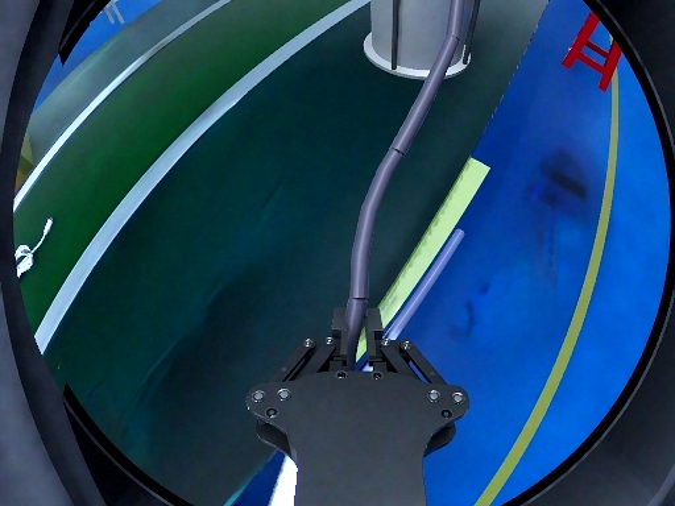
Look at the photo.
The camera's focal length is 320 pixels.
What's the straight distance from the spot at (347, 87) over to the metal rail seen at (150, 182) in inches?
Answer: ~11.6 inches
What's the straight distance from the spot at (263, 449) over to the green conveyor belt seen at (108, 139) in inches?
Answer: ~20.8 inches
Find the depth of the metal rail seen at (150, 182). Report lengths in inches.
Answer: ~14.7 inches
